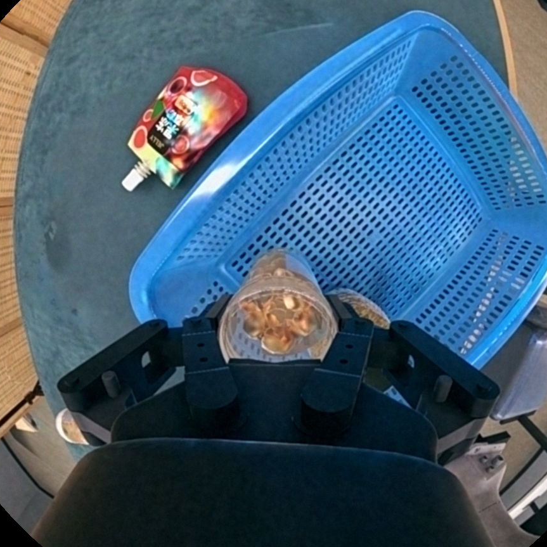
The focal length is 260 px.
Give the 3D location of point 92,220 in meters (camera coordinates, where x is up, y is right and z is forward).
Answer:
(0.062, -0.224, 0.258)

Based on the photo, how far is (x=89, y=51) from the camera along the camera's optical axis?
0.197m

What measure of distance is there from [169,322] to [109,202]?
18.4 cm

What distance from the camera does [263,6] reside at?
0.605 feet

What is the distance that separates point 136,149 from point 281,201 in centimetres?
16.0

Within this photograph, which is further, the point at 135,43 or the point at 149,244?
the point at 135,43

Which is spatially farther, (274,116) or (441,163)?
(441,163)

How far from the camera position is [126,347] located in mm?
83

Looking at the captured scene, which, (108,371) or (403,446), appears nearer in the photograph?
(403,446)

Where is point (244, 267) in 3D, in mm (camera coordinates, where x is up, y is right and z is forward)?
(6, -29, 259)

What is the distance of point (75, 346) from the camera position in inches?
12.14

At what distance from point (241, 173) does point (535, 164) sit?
0.258 metres

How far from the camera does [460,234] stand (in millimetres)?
238

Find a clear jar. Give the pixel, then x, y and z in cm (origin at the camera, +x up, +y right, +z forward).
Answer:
(263, 267), at (0.3, -0.5, 14.7)

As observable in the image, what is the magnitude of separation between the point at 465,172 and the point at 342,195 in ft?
0.507

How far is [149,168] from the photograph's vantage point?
21.8 cm

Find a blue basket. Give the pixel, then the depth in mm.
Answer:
[153, 276], 159 mm

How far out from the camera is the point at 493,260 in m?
0.204

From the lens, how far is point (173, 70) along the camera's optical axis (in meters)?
0.211
